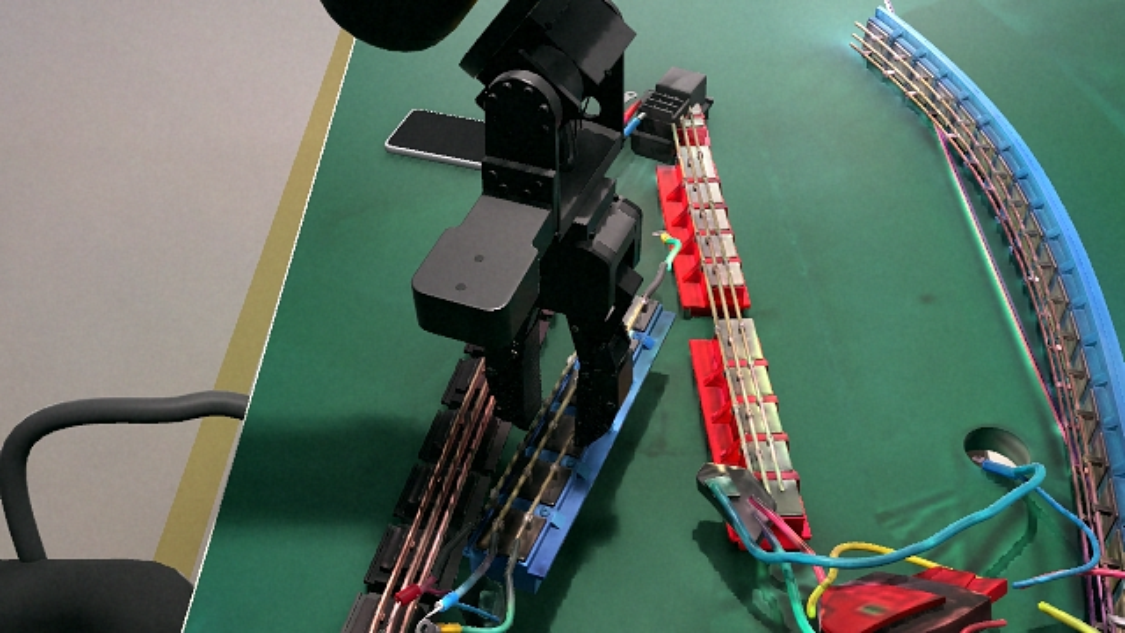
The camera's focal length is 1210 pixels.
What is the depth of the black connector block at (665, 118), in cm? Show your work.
Physical span ≈ 10.1 cm
Endpoints: (634, 153), (705, 75)
Span in the image = √((705 − 634)² + (153 − 75)²) = 105 px
Depth = focal length × physical span / span in the image = 1210 × 10.1 / 105 = 116.4 cm
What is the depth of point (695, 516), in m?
0.808
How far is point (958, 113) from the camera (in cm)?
113.3
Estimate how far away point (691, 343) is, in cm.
91.5
